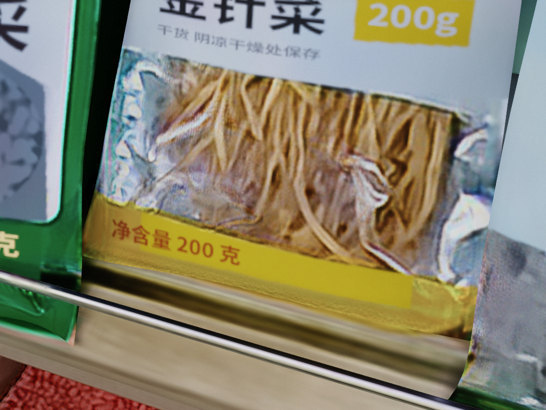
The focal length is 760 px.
Input: Has the spot at (51, 128) got more than 90 centimetres of space between it and the camera?
Output: nope
Input: What's the depth to the spot at (183, 84)?
Output: Estimated at 39.9 centimetres.
Input: Distance of the spot at (250, 28) from the lens?
Output: Close to 37.2 centimetres.
Input: i need the depth for the spot at (243, 255)
Output: 39.1 centimetres, roughly.
Input: Where along the depth axis is the spot at (160, 200), counting from the camera?
Output: Close to 40.9 centimetres.
Input: Camera distance of the spot at (6, 61)?
Output: Maybe 39.0 centimetres.
